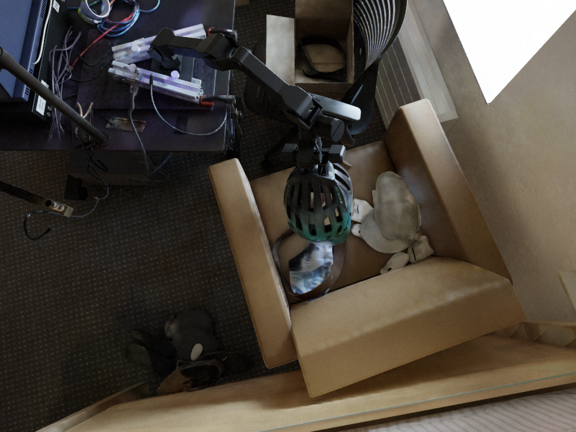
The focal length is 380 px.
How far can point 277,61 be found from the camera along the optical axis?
1416mm

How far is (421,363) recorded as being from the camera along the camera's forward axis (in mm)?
1162

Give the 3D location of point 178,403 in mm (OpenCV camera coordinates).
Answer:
(-357, 612, 1240)

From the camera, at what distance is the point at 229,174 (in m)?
1.234

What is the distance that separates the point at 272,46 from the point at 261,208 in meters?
0.610

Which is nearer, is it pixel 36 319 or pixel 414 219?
pixel 414 219

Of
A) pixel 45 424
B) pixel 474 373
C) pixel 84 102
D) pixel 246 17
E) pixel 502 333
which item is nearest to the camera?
pixel 474 373

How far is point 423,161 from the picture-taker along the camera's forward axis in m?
1.219

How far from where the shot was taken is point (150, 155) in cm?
170.0

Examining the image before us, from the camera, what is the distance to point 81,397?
1.763m

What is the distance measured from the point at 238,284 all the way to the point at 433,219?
0.983 m

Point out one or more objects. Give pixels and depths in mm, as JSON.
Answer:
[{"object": "belt", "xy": [313, 293], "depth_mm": 1249}, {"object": "grey cap", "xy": [384, 232], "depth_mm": 1329}, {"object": "bicycle helmet", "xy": [332, 180], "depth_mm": 1117}]

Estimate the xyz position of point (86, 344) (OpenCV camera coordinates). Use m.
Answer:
(-0.963, 0.614, 1.816)

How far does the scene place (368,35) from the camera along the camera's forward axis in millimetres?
1375

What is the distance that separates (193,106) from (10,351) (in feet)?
5.092

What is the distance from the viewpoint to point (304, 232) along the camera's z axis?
3.990ft

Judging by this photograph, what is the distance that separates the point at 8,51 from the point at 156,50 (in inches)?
16.15

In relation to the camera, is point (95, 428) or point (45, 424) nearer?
point (95, 428)
